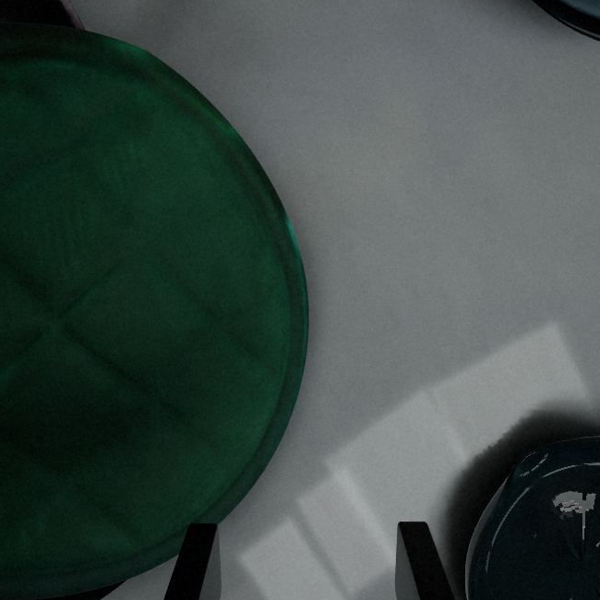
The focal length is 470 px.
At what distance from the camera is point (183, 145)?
0.534 ft

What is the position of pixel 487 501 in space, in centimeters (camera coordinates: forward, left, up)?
(22.8, -9.0, -9.7)

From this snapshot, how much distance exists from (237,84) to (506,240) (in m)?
0.149

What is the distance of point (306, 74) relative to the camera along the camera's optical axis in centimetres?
21.5

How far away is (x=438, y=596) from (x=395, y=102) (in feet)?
0.655

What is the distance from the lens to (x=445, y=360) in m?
0.225

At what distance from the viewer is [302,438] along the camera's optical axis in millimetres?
216

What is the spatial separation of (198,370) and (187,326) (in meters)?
0.019

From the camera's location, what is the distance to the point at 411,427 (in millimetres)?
223

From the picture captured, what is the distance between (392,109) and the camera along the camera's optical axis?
22.1cm

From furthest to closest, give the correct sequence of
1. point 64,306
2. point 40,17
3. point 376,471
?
point 376,471 → point 40,17 → point 64,306

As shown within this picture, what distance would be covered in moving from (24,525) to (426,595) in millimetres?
140

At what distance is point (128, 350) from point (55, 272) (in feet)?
0.116

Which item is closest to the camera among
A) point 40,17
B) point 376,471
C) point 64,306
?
point 64,306

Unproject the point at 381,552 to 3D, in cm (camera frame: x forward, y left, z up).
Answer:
(22.1, -3.8, -11.7)

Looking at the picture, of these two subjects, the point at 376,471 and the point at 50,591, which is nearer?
the point at 50,591

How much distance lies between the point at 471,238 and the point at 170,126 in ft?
0.487

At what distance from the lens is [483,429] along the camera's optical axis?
22.8 centimetres

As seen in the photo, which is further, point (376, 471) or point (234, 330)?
point (376, 471)

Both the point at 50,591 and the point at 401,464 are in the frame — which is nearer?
the point at 50,591

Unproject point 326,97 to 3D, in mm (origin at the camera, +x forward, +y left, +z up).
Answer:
(216, -12, 96)

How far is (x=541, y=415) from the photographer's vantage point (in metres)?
0.232

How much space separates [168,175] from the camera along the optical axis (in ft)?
0.527
